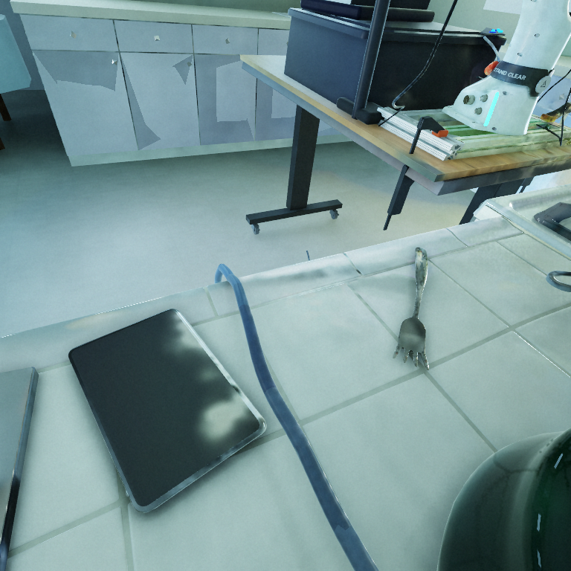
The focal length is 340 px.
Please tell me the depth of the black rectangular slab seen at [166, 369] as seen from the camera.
Roughly 9.2 inches from the viewpoint.
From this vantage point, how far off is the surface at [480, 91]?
About 33.9 inches.
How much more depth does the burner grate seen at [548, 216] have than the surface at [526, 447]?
Around 11.7 inches deeper.
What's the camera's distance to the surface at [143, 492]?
7.0 inches.
